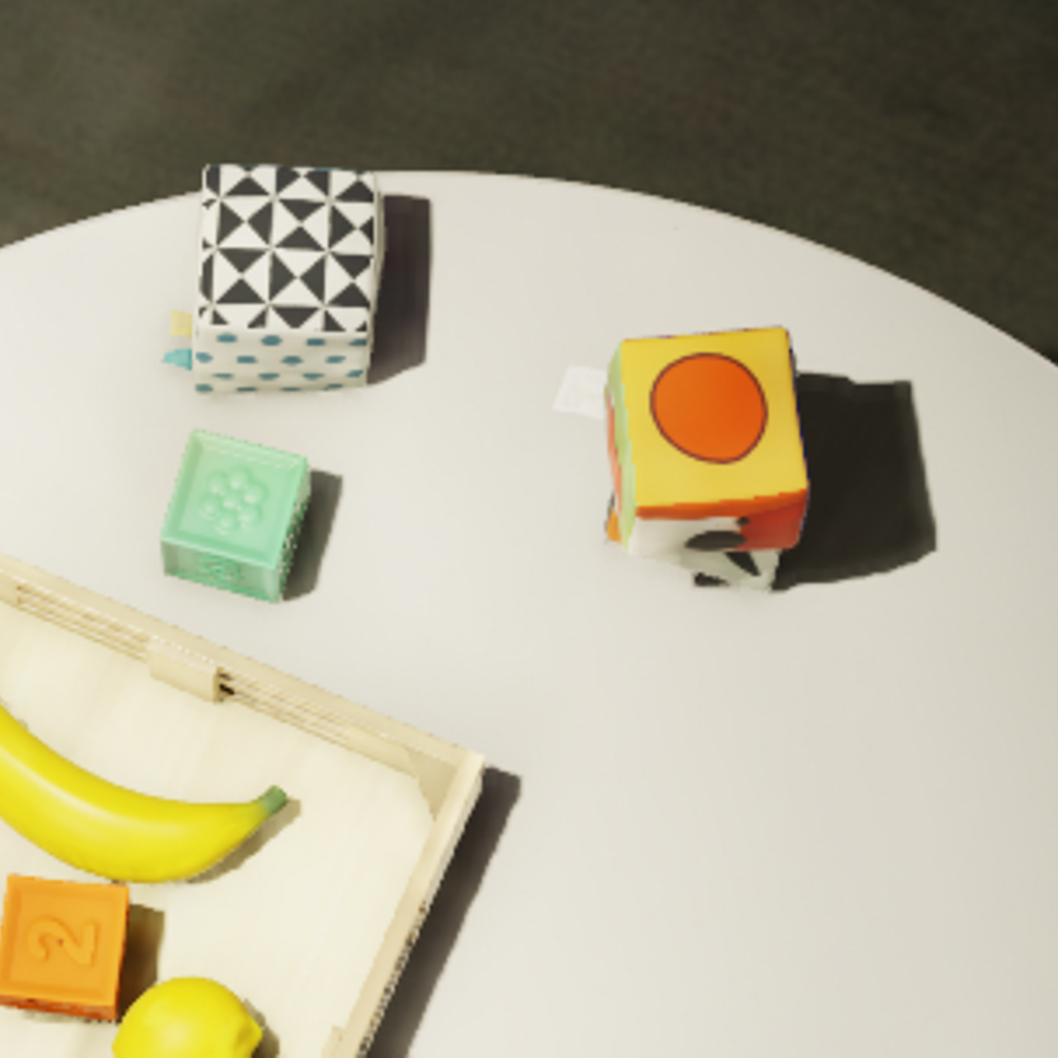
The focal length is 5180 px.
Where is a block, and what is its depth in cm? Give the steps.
Location: (707, 480)
Edge pixels: (696, 332), (715, 551)
Size in pixels = √((715 - 696)² + (551 - 332)²) = 220 px
Physical size ≈ 9.9 cm
Depth = focal length · physical size / size in pixels = 5180 · 9.9 / 220 = 233.1 cm
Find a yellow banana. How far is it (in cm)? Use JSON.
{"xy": [155, 839], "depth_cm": 225.6}
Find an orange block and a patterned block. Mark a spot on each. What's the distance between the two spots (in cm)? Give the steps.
Orange block: pixel (40, 923), depth ≈ 222.1 cm
Patterned block: pixel (288, 260), depth ≈ 231.3 cm
Gap across the image ≈ 29.8 cm
Depth gap = 231.3 - 222.1 = 9.2 cm
Distance = √(gap across the image² + depth gap²) = √(29.8² + 9.2²) = 31.2 cm
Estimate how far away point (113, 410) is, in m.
2.369
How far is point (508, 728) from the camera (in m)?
2.321
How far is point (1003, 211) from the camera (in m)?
3.220
